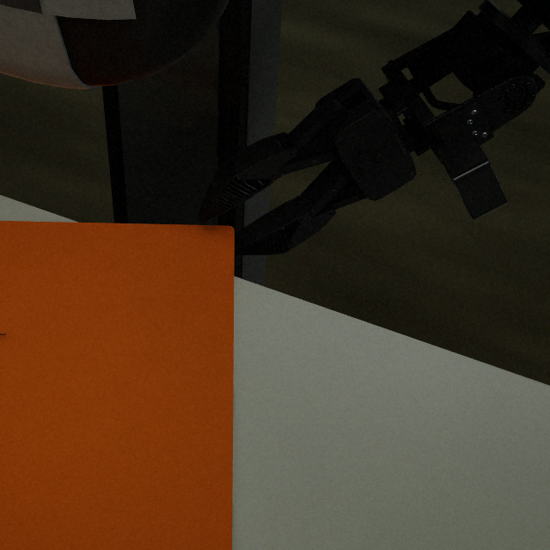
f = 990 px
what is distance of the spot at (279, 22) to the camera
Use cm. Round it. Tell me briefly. Roughly 91 cm.
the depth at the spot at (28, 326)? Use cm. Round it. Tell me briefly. 75 cm or so.
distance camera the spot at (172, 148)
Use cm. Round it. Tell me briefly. 95 cm, roughly.
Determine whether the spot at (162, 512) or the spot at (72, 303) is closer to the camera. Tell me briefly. The spot at (162, 512) is closer to the camera.
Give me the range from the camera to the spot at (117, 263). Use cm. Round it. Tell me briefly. I'd estimate 80 cm.
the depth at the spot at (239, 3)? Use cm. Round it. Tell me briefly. About 81 cm.
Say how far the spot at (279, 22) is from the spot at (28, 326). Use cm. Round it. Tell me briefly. My estimate is 37 cm.
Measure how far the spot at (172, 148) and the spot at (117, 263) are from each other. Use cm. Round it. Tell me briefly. roughly 19 cm
